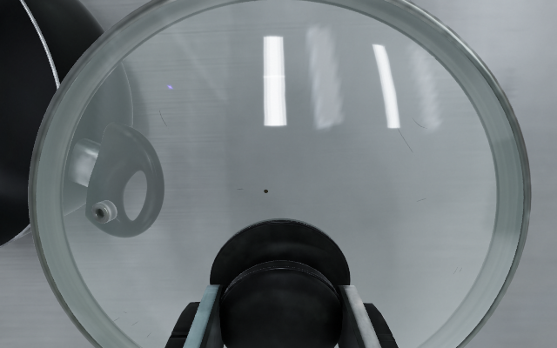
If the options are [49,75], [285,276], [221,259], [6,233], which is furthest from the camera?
[49,75]

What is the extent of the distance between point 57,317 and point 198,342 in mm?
393

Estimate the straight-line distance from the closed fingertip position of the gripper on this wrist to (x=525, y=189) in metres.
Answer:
0.123

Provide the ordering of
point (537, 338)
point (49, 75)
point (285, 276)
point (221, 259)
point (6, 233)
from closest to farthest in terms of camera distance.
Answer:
point (285, 276)
point (221, 259)
point (6, 233)
point (49, 75)
point (537, 338)

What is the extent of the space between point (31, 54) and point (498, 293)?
16.49 inches

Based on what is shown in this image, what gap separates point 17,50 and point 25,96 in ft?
0.142

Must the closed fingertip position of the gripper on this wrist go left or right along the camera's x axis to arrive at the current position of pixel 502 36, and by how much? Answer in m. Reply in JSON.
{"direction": "right", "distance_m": 0.209}

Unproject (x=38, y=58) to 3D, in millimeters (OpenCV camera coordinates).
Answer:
(-236, -114, 248)

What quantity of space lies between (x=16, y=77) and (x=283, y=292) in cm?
34.2

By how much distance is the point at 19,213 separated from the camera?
0.861ft

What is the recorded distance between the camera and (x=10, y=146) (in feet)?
0.889

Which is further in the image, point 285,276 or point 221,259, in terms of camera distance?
point 221,259

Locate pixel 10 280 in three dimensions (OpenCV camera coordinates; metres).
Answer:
(-0.337, 0.134, 0.316)

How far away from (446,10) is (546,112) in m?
0.146

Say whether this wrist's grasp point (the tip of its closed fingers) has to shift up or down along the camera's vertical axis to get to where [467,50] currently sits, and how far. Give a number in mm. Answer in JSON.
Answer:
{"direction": "up", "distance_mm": 99}

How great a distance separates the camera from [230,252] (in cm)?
10.1

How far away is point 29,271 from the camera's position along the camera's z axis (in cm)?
31.2

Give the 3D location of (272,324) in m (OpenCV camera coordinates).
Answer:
(-0.002, 0.049, 0.083)

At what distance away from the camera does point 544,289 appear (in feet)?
0.984

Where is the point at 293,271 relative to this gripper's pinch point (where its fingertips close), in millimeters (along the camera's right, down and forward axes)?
(4, -19, -19)

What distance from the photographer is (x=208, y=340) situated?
73 millimetres

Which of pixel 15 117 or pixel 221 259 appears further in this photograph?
pixel 15 117

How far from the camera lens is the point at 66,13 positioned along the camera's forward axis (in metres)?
0.177

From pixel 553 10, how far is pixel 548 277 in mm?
286

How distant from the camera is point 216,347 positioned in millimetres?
81

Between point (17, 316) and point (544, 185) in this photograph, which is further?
point (17, 316)

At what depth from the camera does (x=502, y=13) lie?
9.13 inches
